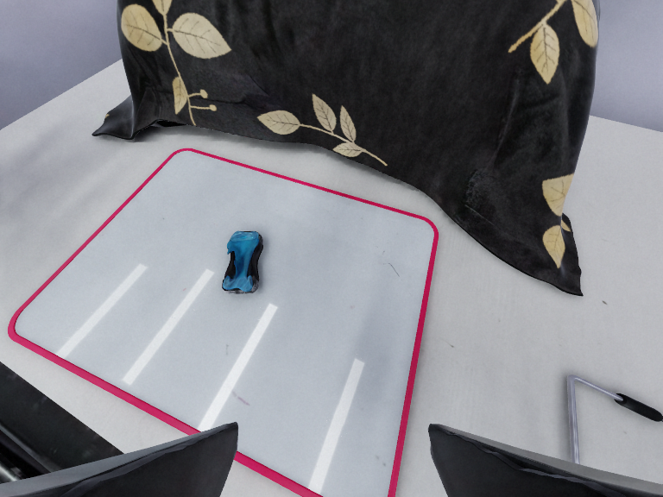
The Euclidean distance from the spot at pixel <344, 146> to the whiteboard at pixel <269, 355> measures 27.8 centimetres.
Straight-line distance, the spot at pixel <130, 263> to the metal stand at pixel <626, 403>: 52.9 centimetres.
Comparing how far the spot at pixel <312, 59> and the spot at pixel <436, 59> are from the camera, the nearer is the spot at pixel <436, 59>.
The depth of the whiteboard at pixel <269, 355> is 20.1 centimetres.
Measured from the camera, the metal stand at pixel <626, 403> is 18.1 centimetres away.
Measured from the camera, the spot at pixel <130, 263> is 24.1 centimetres away.
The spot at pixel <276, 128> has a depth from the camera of 28.9 centimetres.
